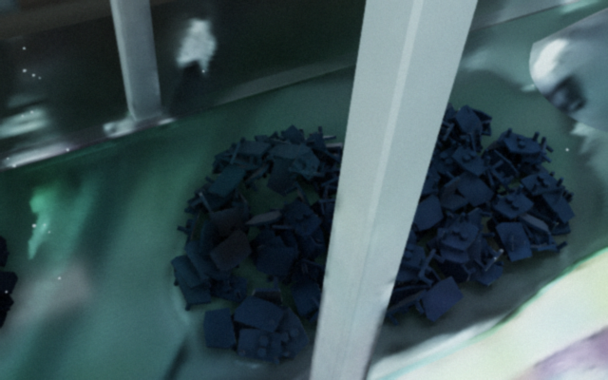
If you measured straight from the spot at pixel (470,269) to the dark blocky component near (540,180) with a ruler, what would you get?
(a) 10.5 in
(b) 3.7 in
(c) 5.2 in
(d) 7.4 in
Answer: d
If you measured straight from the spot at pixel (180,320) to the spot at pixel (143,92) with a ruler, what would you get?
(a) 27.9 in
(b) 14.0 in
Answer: b
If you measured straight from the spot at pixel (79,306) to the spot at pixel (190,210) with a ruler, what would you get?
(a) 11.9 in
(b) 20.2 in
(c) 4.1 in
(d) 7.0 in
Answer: d
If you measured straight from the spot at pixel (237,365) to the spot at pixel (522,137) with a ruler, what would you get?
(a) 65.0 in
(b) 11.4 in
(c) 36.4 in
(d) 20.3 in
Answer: d
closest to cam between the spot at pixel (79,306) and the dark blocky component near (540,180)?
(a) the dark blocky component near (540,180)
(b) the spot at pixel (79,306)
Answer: b
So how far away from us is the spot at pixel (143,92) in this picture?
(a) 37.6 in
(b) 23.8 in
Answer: a
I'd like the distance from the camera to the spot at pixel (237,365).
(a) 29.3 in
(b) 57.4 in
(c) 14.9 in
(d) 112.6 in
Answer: a
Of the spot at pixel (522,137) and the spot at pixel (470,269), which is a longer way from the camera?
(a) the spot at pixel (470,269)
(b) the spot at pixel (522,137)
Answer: b
